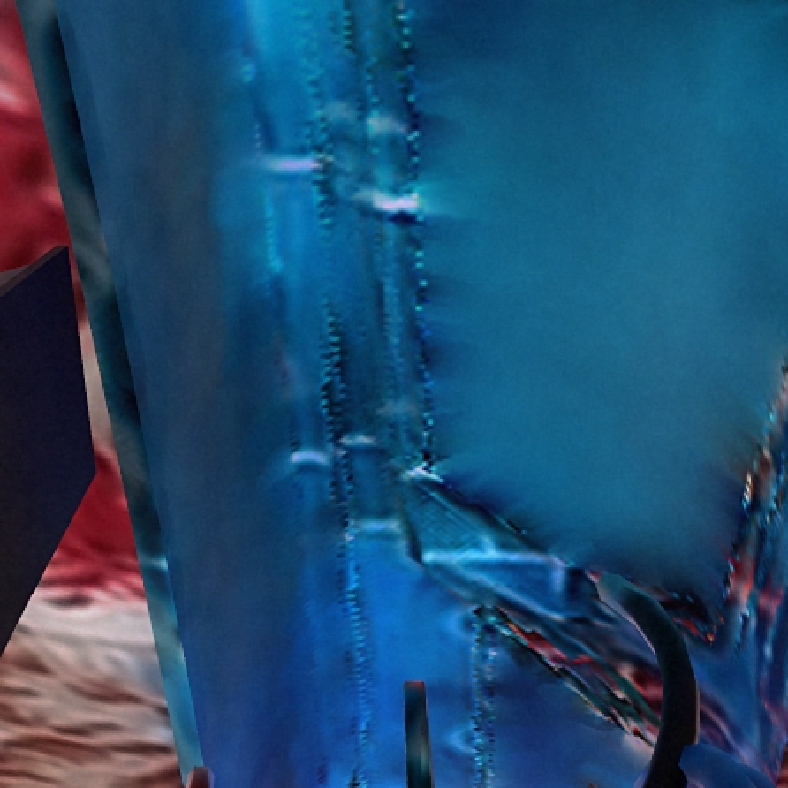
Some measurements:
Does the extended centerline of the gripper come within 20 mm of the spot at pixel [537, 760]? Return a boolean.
false

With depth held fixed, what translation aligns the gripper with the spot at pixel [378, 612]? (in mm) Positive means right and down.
[-6, 27]

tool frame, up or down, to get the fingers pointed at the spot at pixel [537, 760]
down

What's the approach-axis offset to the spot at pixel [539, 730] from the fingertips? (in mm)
13

